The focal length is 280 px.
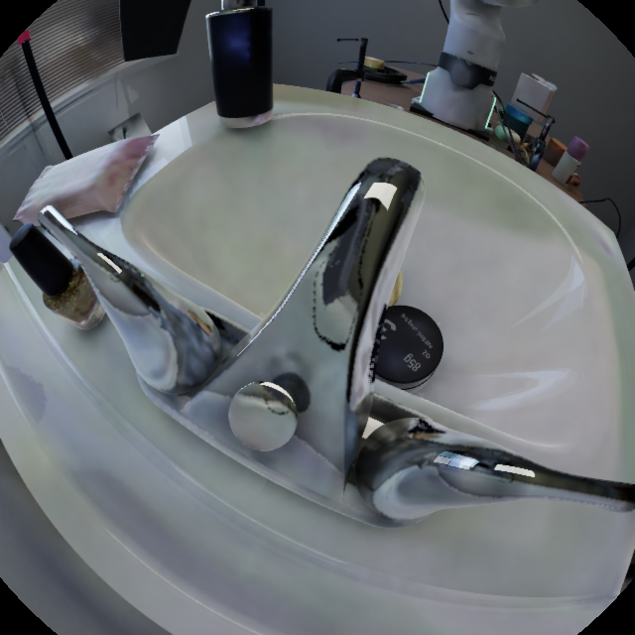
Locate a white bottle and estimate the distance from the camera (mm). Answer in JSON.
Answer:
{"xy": [570, 164], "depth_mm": 329}

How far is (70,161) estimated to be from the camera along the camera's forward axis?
0.188m

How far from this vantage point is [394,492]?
2.53 inches

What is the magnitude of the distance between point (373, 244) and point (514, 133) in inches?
24.90

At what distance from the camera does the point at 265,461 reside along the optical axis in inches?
3.45

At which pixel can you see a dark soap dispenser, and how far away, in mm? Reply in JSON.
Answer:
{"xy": [247, 90], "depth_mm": 209}

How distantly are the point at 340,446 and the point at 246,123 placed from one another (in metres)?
0.303

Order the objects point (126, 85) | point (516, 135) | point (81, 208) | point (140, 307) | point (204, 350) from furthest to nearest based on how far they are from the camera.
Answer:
point (126, 85), point (516, 135), point (81, 208), point (204, 350), point (140, 307)

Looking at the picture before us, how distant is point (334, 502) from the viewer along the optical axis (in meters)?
0.085

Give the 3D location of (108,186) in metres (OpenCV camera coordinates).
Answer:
(-0.173, -0.109, 0.171)

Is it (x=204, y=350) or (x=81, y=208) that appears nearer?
(x=204, y=350)

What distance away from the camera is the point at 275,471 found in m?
0.090

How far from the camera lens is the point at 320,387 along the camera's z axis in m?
0.086

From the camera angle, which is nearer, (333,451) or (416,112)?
(333,451)

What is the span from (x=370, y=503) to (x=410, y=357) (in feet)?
0.506

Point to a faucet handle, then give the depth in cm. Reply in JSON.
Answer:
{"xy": [417, 466], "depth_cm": 5.9}

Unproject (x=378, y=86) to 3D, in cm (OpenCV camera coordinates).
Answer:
(15.1, -57.0, 52.5)

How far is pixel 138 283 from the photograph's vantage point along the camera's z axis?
0.069 meters

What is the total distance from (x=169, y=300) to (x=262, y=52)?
26.5 cm

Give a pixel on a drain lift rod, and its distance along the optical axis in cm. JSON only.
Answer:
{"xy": [266, 420], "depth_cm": 6.8}

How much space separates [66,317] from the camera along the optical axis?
108 mm

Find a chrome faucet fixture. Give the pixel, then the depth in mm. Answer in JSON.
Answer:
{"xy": [157, 345], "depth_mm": 77}
